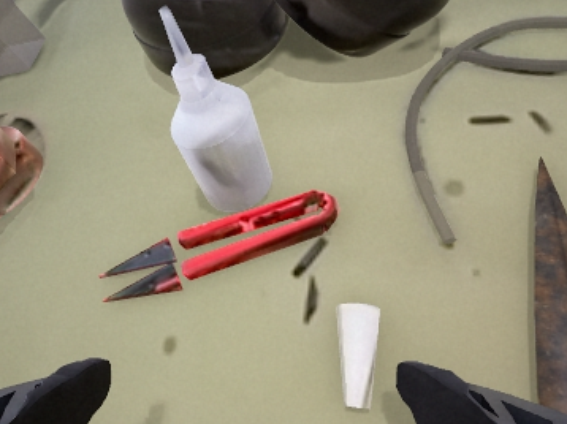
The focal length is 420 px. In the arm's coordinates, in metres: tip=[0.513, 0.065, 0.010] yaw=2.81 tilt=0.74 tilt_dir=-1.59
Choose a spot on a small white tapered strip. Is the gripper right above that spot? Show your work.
Small white tapered strip: at (355, 363)
Spot straight below the gripper: (277, 409)
Offset right in the picture: about 0.031 m
Offset up in the picture: about 0.013 m
Picture right, in the arm's axes = (cos(yaw), sin(yaw)) = (cos(2.81), sin(2.81)) = (-0.946, 0.326)
Picture up, in the arm's axes = (-sin(yaw), cos(yaw)) = (-0.326, -0.946)
Move = offset right * picture right + offset up * picture up = 0.031 * (-0.946, 0.326) + 0.013 * (-0.326, -0.946) = (-0.034, -0.002) m
Target = tip + move = (0.513, 0.065) + (-0.034, -0.002) = (0.479, 0.063) m
Distance to move = sqrt((-0.034)^2 + (-0.002)^2) = 0.034 m
Lined up (within 0.02 m)? 0.034 >= 0.02, so no
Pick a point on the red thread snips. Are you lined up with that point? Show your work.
Red thread snips: at (276, 236)
Spot straight below the gripper: (277, 409)
Offset right in the picture: about 0.004 m
Offset up in the picture: about 0.067 m
Picture right, in the arm's axes = (cos(yaw), sin(yaw)) = (cos(2.81), sin(2.81)) = (-0.946, 0.326)
Picture up, in the arm's axes = (-sin(yaw), cos(yaw)) = (-0.326, -0.946)
Move = offset right * picture right + offset up * picture up = 0.004 * (-0.946, 0.326) + 0.067 * (-0.326, -0.946) = (-0.026, -0.062) m
Target = tip + move = (0.513, 0.065) + (-0.026, -0.062) = (0.487, 0.003) m
Distance to move = sqrt((-0.026)^2 + (-0.062)^2) = 0.067 m
Lined up (within 0.02 m)? 0.067 >= 0.02, so no
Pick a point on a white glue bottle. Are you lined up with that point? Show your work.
White glue bottle: at (238, 149)
Spot straight below the gripper: (277, 409)
Offset right in the picture: about -0.004 m
Offset up in the picture: about 0.091 m
Picture right, in the arm's axes = (cos(yaw), sin(yaw)) = (cos(2.81), sin(2.81)) = (-0.946, 0.326)
Picture up, in the arm's axes = (-sin(yaw), cos(yaw)) = (-0.326, -0.946)
Move = offset right * picture right + offset up * picture up = -0.004 * (-0.946, 0.326) + 0.091 * (-0.326, -0.946) = (-0.026, -0.087) m
Target = tip + move = (0.513, 0.065) + (-0.026, -0.087) = (0.487, -0.022) m
Distance to move = sqrt((-0.026)^2 + (-0.087)^2) = 0.091 m
Lined up (within 0.02 m)? 0.091 >= 0.02, so no
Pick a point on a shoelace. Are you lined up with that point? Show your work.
Shoelace: at (490, 34)
Spot straight below the gripper: (277, 409)
Offset right in the picture: about 0.119 m
Offset up in the picture: about 0.169 m
Picture right, in the arm's axes = (cos(yaw), sin(yaw)) = (cos(2.81), sin(2.81)) = (-0.946, 0.326)
Picture up, in the arm's axes = (-sin(yaw), cos(yaw)) = (-0.326, -0.946)
Move = offset right * picture right + offset up * picture up = 0.119 * (-0.946, 0.326) + 0.169 * (-0.326, -0.946) = (-0.168, -0.121) m
Target = tip + move = (0.513, 0.065) + (-0.168, -0.121) = (0.345, -0.056) m
Distance to move = sqrt((-0.168)^2 + (-0.121)^2) = 0.207 m
Lined up (within 0.02 m)? 0.207 >= 0.02, so no
